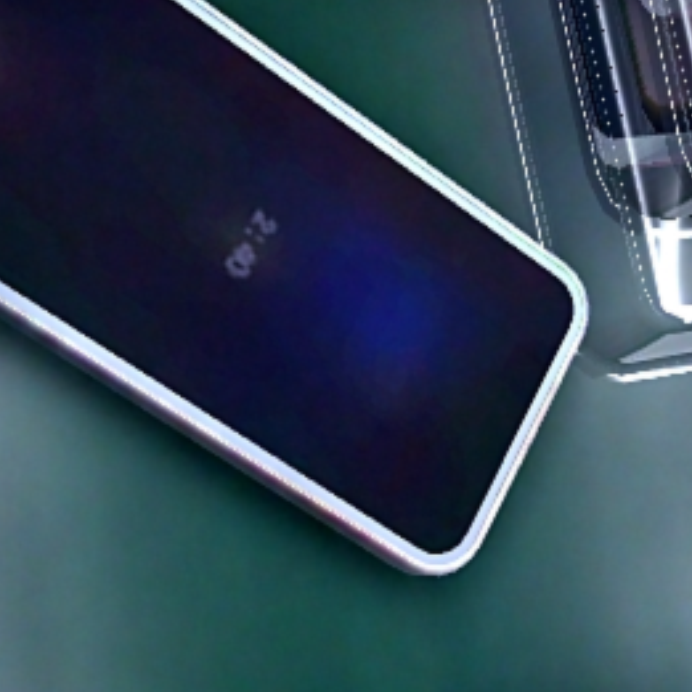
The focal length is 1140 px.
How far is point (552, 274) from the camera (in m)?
0.249
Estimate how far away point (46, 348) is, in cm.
22.3
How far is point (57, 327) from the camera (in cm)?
21.3
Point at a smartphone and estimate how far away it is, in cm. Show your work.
Position in the image: (104, 224)
Edge pixels: (94, 379), (299, 71)
Size in the image = √((299 − 94)² + (379 − 71)²) = 370 px
Real size ≈ 7.7 cm
Distance = focal length × real size ÷ size in the image = 1140 × 7.7 ÷ 370 = 23.7 cm
